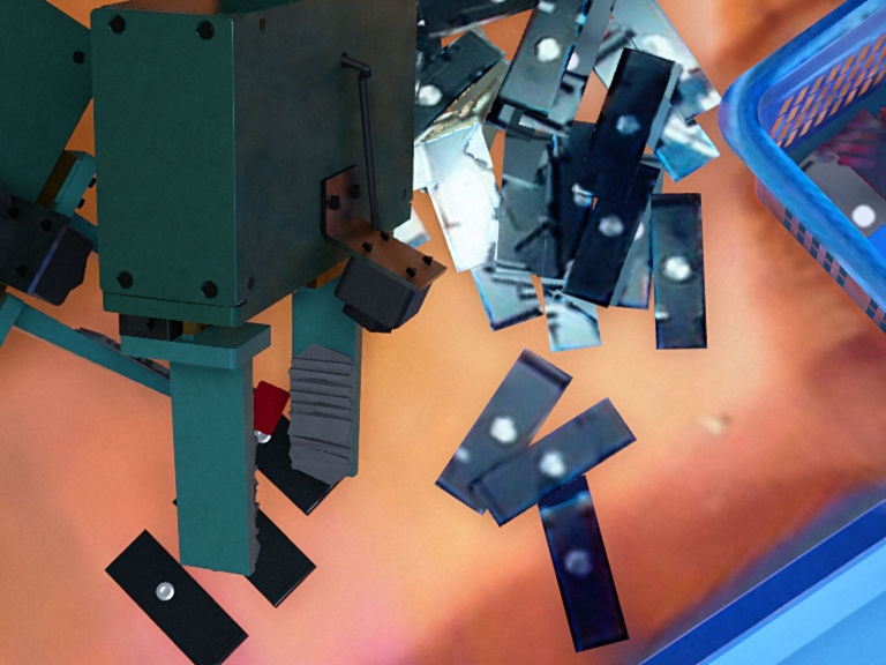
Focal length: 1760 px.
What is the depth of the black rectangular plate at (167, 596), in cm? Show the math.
True span ≈ 5.8 cm
Edges: (124, 549), (228, 656)
Span in the image = √((228 − 124)² + (656 − 549)²) = 149 px
Distance from the camera = focal length × true span ÷ span in the image = 1760 × 5.8 ÷ 149 = 68.5 cm
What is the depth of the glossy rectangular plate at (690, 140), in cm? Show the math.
True span ≈ 2.1 cm
Edges: (654, 153), (696, 122)
Span in the image = √((696 − 654)² + (153 − 122)²) = 52 px
Distance from the camera = focal length × true span ÷ span in the image = 1760 × 2.1 ÷ 52 = 71.1 cm
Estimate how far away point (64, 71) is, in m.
0.57
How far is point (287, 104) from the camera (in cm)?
51.4
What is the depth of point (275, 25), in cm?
49.9
